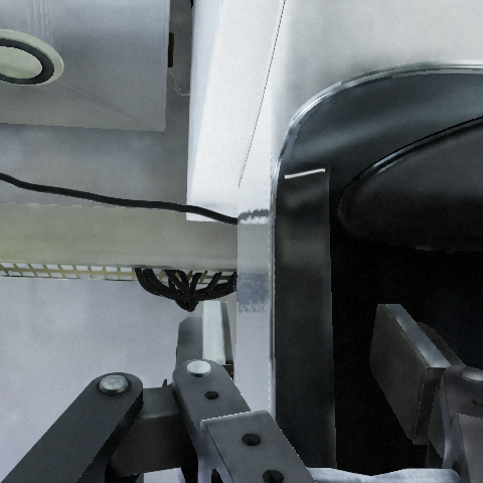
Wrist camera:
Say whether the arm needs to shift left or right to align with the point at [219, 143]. left
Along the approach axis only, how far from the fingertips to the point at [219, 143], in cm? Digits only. 11
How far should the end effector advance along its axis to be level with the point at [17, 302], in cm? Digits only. 32
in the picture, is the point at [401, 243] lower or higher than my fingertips higher
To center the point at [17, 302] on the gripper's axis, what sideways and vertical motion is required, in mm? left by 206 / down by 141
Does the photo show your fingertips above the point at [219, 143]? no
